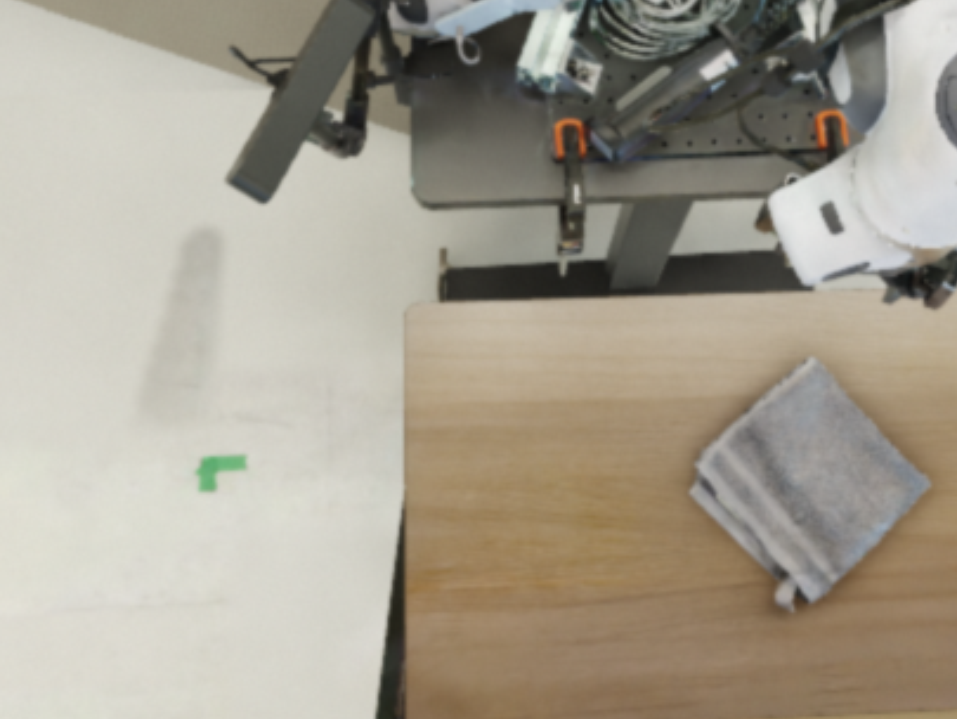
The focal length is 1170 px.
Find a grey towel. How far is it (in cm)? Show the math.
Location: (799, 509)
Edge pixels: (739, 418), (864, 554)
Span in pixels = √((864 − 739)² + (554 − 418)²) = 185 px
True span ≈ 17.2 cm
Distance = focal length × true span / span in pixels = 1170 × 17.2 / 185 = 108.8 cm
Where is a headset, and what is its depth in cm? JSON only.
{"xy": [454, 1], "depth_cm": 110.6}
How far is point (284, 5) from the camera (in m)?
2.092
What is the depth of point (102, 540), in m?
1.801
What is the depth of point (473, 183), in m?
1.175
